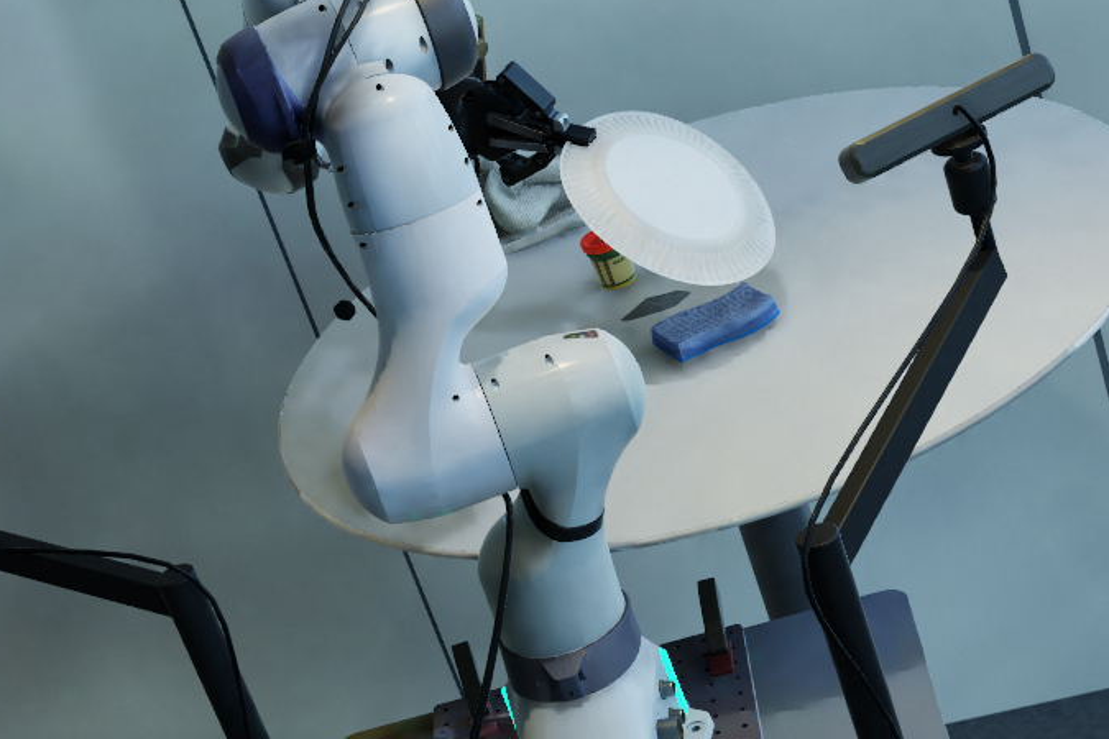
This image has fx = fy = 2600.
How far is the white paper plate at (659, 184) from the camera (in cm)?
250.1
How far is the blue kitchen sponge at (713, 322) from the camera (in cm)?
255.8
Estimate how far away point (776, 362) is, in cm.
245.6
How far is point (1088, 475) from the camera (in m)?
3.491
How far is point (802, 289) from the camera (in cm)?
257.2
